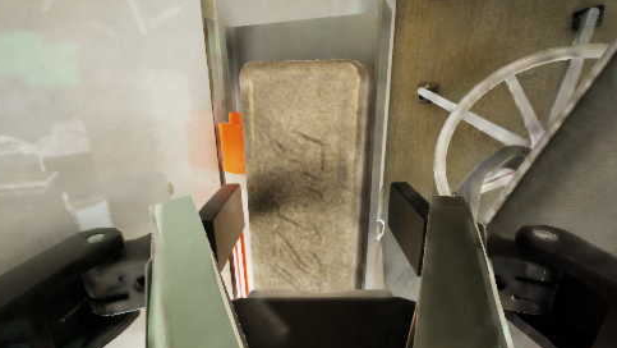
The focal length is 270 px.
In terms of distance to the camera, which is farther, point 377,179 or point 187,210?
point 377,179

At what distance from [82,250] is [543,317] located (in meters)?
0.120

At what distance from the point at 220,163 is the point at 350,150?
7.8cm

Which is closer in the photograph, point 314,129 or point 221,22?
point 314,129

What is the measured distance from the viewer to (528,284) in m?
0.070

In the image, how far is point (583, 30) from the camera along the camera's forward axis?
642mm

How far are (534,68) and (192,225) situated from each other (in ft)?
3.416

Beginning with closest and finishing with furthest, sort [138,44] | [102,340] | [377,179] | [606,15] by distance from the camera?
[102,340] → [138,44] → [377,179] → [606,15]

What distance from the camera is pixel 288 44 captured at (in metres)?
0.126

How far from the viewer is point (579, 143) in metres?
0.204

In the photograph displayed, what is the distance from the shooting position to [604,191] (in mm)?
206

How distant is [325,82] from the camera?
94mm

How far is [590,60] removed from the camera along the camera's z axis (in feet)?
2.400

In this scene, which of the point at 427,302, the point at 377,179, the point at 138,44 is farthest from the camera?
the point at 377,179

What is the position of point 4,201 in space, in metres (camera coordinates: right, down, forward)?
(-0.076, 0.007, 0.068)

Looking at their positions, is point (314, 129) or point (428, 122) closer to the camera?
point (314, 129)

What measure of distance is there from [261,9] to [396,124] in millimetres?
876

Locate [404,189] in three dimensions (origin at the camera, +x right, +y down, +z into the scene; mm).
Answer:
(38, 6, 108)

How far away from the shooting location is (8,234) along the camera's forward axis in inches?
2.73

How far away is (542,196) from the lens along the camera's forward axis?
22.1 centimetres

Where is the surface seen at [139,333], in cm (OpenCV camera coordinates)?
(-6.7, 6.3, 10.8)

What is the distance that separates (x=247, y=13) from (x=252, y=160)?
0.291 feet

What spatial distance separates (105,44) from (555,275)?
14.3cm
